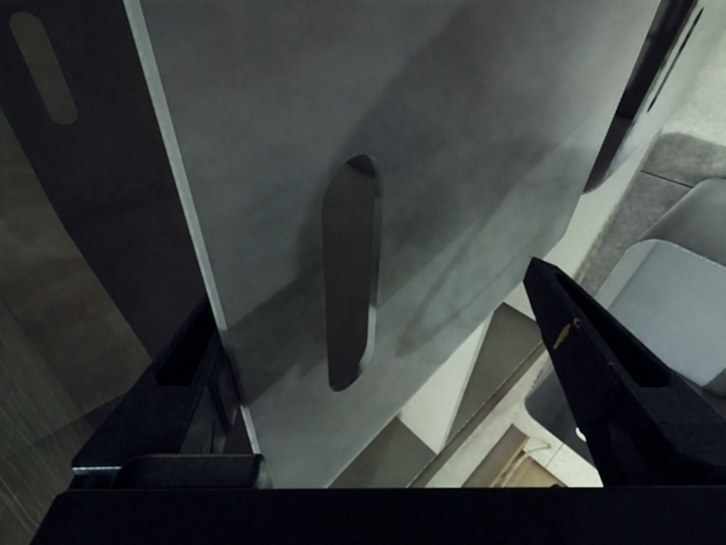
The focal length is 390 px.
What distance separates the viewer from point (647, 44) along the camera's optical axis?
0.530 m

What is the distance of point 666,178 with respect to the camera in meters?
0.622

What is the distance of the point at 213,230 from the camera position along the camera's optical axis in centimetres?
6.8

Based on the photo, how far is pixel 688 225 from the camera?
43.2 cm

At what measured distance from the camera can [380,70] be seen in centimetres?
8.1

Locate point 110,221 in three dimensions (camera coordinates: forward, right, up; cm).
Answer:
(36.9, -23.8, 4.9)

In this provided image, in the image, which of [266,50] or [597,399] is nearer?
[266,50]

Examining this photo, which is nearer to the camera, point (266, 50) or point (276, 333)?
point (266, 50)

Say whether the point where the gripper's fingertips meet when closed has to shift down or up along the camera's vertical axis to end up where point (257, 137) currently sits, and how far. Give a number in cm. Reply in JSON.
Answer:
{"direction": "up", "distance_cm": 2.3}

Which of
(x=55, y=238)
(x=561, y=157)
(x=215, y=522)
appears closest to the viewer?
(x=215, y=522)

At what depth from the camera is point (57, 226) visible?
19.11 inches

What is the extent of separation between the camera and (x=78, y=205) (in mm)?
369

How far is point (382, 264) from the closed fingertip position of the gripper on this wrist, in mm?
11

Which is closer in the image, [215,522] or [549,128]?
[215,522]

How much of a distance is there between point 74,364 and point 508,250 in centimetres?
65.6

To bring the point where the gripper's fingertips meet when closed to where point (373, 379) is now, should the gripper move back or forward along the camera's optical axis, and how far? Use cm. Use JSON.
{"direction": "forward", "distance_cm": 2.4}

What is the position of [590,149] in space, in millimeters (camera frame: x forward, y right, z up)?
(252, 147, 79)

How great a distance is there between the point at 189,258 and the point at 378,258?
0.843 feet

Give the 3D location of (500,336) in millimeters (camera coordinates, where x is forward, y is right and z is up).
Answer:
(825, 291, -136)

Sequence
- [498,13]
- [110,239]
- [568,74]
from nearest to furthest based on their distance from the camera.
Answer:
1. [498,13]
2. [568,74]
3. [110,239]

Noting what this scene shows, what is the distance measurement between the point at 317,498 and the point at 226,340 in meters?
0.041

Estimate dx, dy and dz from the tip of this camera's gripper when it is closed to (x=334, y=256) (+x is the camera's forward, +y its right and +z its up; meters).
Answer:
(0.200, -0.033, 0.013)

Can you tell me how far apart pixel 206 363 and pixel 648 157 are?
2.502 ft

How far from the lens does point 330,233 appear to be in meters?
0.353

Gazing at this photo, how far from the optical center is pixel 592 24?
0.159 m

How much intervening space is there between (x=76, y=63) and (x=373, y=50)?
36.7 cm

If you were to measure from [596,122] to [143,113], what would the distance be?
380mm
